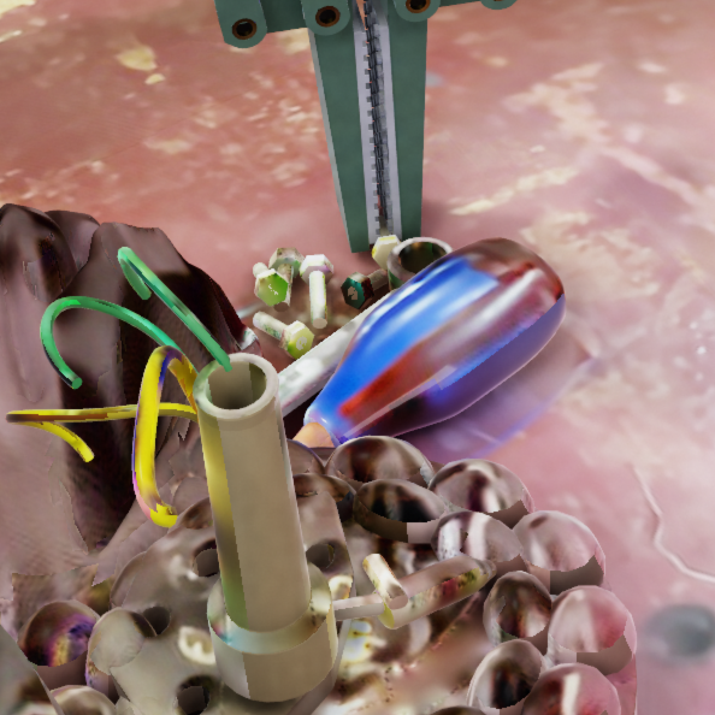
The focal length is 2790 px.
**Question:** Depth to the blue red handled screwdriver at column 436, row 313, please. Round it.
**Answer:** approx. 66 centimetres

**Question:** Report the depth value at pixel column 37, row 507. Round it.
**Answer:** approx. 58 centimetres

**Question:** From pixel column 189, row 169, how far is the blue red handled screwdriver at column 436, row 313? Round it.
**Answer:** approx. 11 centimetres

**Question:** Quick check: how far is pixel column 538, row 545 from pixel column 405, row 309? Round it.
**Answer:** approx. 10 centimetres

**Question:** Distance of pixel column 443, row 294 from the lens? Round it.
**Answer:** approx. 67 centimetres

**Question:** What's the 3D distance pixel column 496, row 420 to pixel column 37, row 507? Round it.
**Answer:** approx. 13 centimetres

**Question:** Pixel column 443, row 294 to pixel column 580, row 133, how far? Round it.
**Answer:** approx. 10 centimetres

